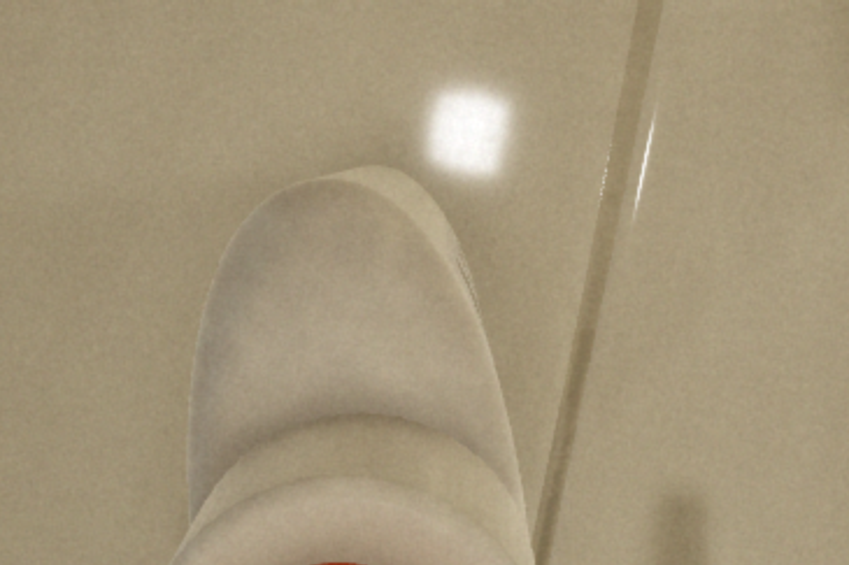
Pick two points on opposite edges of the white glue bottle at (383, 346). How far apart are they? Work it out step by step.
Physical span ≈ 2.2 cm
Opposite edges: (195, 344), (490, 348)
Apparent span = √((490 − 195)² + (348 − 344)²) = 295 px
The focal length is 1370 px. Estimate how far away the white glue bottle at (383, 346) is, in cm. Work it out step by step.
Depth = focal length × physical span / apparent span = 1370 × 2.2 / 295 = 10.2 cm
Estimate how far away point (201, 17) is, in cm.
18.8
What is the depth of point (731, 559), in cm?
20.7
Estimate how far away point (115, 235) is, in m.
0.195
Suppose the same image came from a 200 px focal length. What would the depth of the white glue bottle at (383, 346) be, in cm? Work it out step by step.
Depth = focal length × physical span / apparent span = 200 × 2.2 / 295 = 1.5 cm
